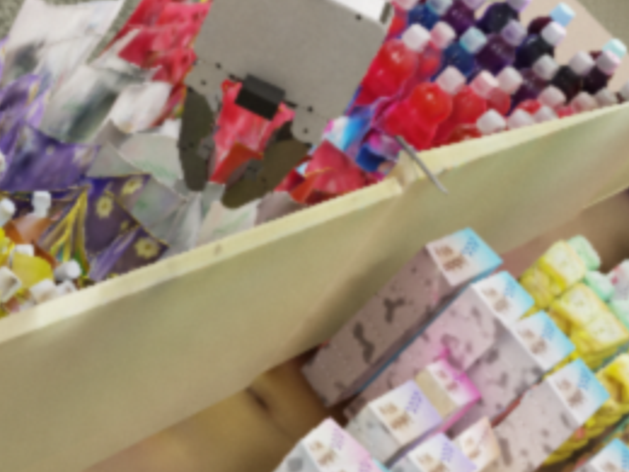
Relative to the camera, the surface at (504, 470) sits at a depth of 186 centimetres.
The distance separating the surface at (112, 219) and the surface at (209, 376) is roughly 21 centimetres.
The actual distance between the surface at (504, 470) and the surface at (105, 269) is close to 54 centimetres.
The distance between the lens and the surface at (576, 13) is 344 centimetres.
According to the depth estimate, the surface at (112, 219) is 160 centimetres from the camera.
